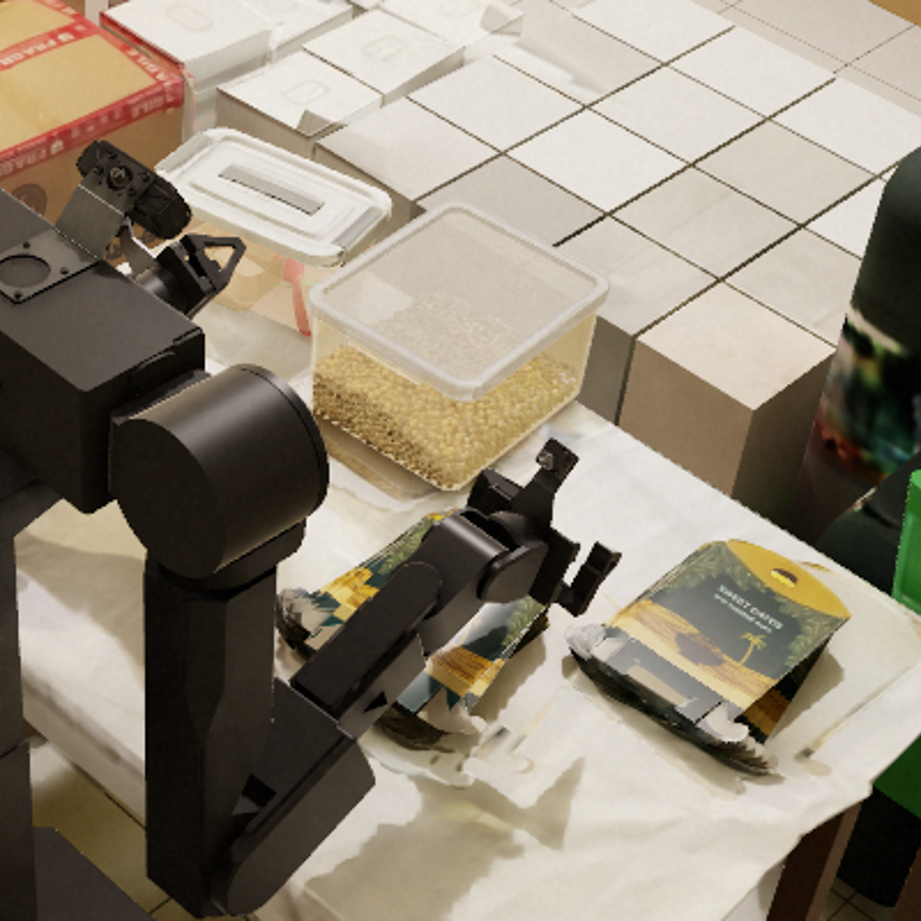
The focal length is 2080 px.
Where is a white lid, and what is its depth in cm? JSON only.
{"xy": [215, 162], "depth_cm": 234.6}
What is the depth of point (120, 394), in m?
1.442
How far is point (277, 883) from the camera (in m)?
1.659
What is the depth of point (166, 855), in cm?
163.3
